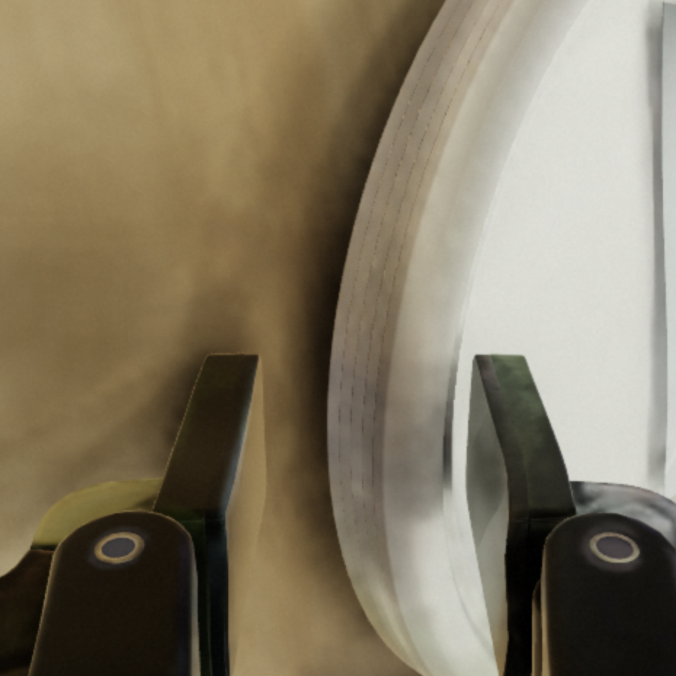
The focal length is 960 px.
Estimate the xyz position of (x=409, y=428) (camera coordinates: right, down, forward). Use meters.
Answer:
(0.009, 0.011, 0.118)

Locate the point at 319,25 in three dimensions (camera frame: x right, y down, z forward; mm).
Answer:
(-2, -41, 123)

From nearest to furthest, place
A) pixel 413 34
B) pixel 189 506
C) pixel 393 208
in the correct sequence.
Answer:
1. pixel 189 506
2. pixel 393 208
3. pixel 413 34

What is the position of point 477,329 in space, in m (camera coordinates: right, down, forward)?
(0.021, -0.001, 0.146)

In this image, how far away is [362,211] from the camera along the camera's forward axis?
0.12 m

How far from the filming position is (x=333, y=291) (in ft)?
0.46

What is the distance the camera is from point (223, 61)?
11.5cm

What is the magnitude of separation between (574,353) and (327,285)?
0.06 metres

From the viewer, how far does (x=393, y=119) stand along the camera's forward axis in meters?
0.12

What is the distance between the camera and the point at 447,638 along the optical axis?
137mm

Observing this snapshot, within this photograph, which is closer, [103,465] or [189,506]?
[189,506]

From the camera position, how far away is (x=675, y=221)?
17.6 centimetres

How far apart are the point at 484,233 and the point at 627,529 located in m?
0.05

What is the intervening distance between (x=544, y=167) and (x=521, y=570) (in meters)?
0.07

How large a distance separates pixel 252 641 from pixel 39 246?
0.07 meters

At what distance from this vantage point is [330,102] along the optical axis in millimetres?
129

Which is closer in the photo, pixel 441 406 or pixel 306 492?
pixel 441 406

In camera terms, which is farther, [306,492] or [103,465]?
[306,492]

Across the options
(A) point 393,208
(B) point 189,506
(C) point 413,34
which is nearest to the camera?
(B) point 189,506

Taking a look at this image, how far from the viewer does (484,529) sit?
113 mm

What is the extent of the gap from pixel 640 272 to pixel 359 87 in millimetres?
76

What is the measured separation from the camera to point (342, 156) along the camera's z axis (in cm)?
13.3
